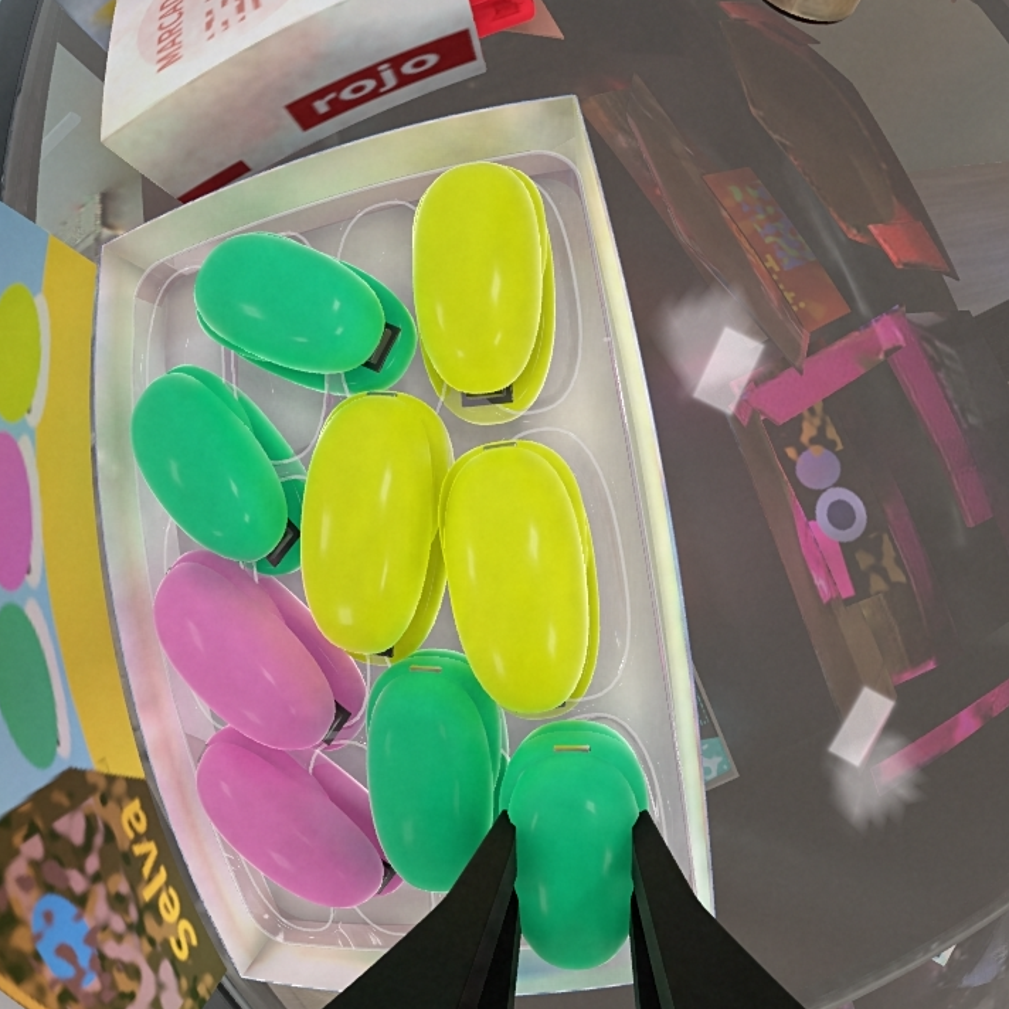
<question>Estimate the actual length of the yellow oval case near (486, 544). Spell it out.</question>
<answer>Fifty-two millimetres</answer>
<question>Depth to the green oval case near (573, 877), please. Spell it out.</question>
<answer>Ninety-three millimetres</answer>
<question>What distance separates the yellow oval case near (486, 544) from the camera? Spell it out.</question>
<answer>One hundred five millimetres</answer>
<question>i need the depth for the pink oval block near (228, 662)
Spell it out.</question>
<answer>One hundred three millimetres</answer>
